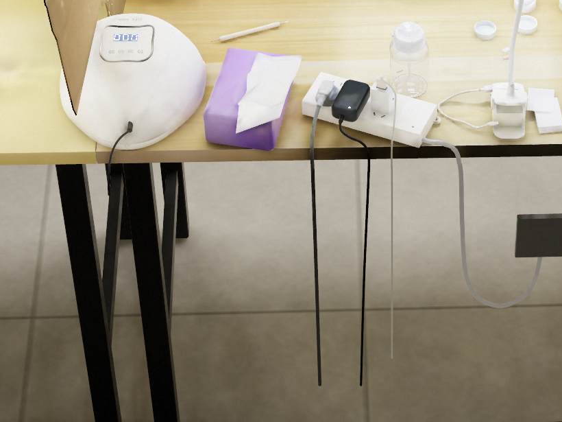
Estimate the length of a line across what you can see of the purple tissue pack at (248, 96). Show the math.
True size ≈ 11.1 cm
Edge pixels: (213, 86), (285, 108)
Apparent size = √((285 − 213)² + (108 − 86)²) = 75 px
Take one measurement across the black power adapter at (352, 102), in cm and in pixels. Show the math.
True size ≈ 4.2 cm
Edge pixels: (337, 94), (363, 108)
Apparent size = √((363 − 337)² + (108 − 94)²) = 30 px
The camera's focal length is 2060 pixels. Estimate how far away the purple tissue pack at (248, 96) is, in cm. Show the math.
Depth = focal length × true size / apparent size = 2060 × 11.1 / 75 = 304.9 cm
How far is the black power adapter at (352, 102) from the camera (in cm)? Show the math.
Depth = focal length × true size / apparent size = 2060 × 4.2 / 30 = 288.4 cm
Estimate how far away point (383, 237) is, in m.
3.88
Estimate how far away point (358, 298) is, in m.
3.77
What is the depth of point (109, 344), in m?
3.38
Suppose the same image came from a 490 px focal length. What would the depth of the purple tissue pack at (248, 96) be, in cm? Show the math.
Depth = focal length × true size / apparent size = 490 × 11.1 / 75 = 72.5 cm
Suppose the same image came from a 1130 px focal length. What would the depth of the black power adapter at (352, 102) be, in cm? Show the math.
Depth = focal length × true size / apparent size = 1130 × 4.2 / 30 = 158.2 cm
